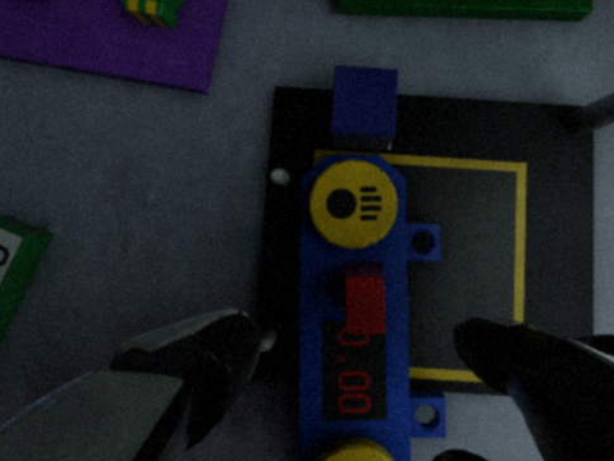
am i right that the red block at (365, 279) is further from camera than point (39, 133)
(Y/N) N.
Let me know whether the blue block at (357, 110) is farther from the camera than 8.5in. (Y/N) N.
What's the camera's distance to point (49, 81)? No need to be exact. Approx. 7in.
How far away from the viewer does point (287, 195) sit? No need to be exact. Approx. 6in.
